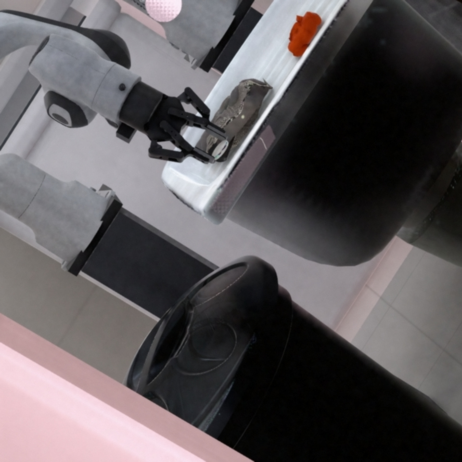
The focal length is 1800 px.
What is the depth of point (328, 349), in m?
3.22
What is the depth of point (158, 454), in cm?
184.8
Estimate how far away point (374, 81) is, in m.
2.96
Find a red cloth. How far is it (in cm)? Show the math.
Location: (305, 25)
Opposite edges: (291, 52), (312, 12)
Apparent size = √((312 − 291)² + (52 − 12)²) = 45 px
Actual size ≈ 8.1 cm
Depth = focal length × actual size ÷ apparent size = 1800 × 8.1 ÷ 45 = 324.0 cm
